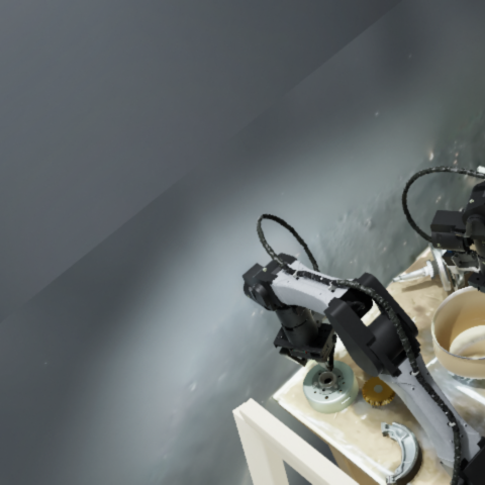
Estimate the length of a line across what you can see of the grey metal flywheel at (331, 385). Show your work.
Physical span ≈ 10.4 cm
Endpoints: (306, 399), (354, 374)
Span in pixels = √((354 - 306)² + (399 - 374)²) = 54 px
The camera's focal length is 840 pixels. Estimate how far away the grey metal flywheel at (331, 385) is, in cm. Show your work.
Distance = focal length · physical span / span in pixels = 840 · 10.4 / 54 = 161.8 cm
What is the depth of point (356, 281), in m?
1.248
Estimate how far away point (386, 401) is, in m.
1.589
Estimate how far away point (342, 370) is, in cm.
164.7
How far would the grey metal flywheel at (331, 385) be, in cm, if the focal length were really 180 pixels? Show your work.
Distance = focal length · physical span / span in pixels = 180 · 10.4 / 54 = 34.7 cm
